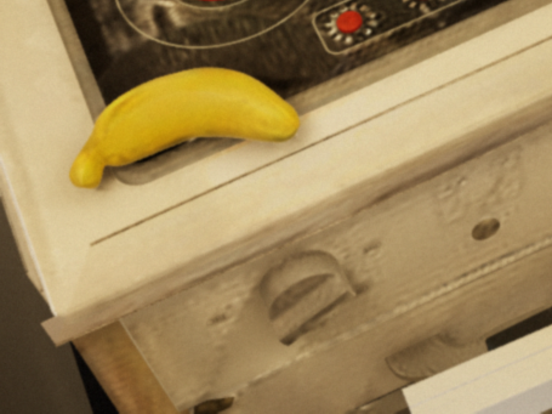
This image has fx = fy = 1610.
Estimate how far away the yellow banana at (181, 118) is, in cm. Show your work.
Real span ≈ 8.5 cm
Endpoints: (86, 142), (277, 95)
Span in the image = sqrt((277 - 86)^2 + (142 - 95)^2) = 197 px
Distance from the camera = focal length * real span / span in the image = 1610 * 8.5 / 197 = 69.5 cm
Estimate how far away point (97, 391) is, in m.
1.451
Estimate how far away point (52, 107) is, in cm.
73.8
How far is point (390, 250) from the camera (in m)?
0.742
